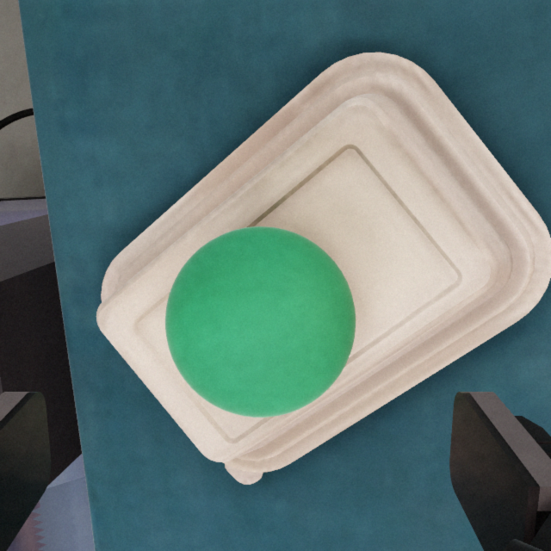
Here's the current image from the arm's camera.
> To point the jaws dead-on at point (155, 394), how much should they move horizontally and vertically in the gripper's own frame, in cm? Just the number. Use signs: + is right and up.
(-4.4, -4.2)
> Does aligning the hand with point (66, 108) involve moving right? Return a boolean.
False
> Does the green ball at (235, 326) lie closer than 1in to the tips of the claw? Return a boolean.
False
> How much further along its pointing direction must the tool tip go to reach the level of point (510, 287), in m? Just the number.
0.100
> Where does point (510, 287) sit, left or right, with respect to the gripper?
right
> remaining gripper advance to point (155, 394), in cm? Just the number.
10.7
